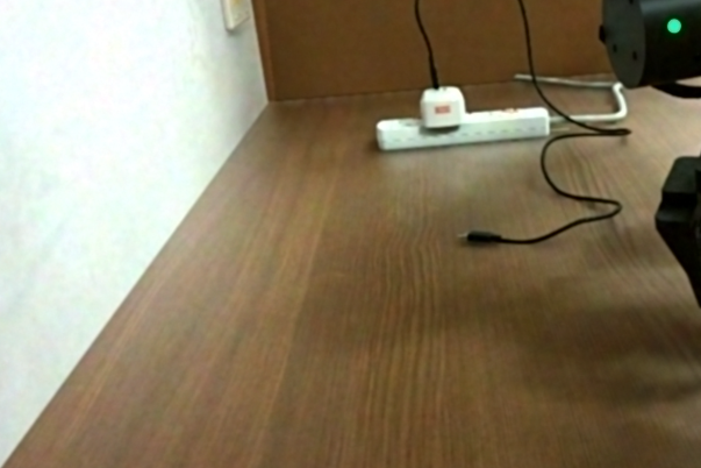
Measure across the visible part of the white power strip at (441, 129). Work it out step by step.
True size: about 20.2 cm
Edges: (377, 135), (549, 120)
Size in pixels = sqrt((549 - 377)^2 + (135 - 120)^2) = 173 px
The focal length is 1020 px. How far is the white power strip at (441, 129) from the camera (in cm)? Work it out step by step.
Depth = focal length * true size / size in pixels = 1020 * 20.2 / 173 = 119.1 cm
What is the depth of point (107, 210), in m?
0.779
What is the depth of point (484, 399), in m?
0.586
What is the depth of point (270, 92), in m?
1.571
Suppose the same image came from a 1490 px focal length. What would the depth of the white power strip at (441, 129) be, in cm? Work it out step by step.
Depth = focal length * true size / size in pixels = 1490 * 20.2 / 173 = 174.0 cm
